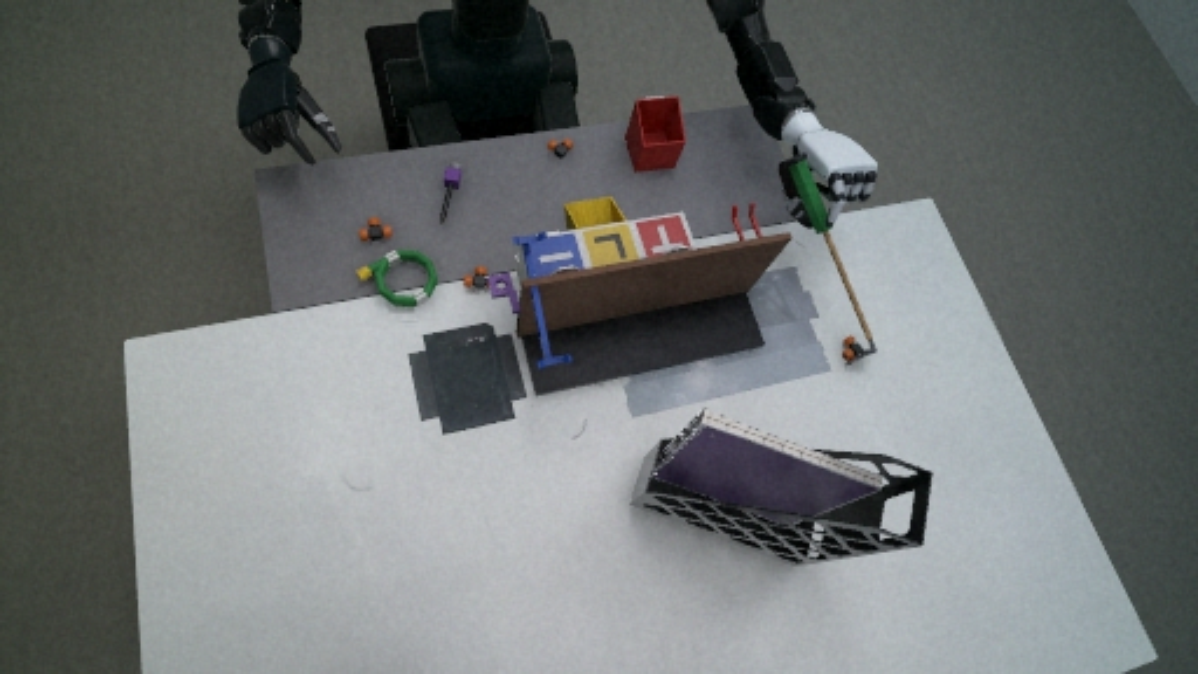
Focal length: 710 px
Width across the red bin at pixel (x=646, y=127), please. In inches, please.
3.8
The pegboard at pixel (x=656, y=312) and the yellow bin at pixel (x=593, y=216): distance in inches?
6.8
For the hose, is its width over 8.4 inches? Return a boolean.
False
